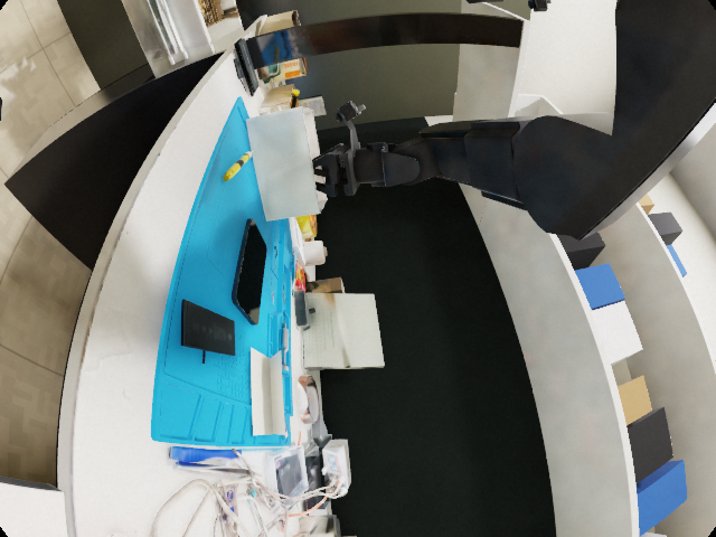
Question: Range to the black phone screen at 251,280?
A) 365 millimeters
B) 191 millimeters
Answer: A) 365 millimeters

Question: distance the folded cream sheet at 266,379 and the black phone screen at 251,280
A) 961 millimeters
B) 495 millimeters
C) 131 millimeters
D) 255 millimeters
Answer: C) 131 millimeters

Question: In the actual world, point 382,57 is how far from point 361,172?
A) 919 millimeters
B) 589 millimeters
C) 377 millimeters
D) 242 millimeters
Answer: A) 919 millimeters

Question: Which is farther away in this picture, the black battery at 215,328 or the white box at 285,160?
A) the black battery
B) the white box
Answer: B) the white box

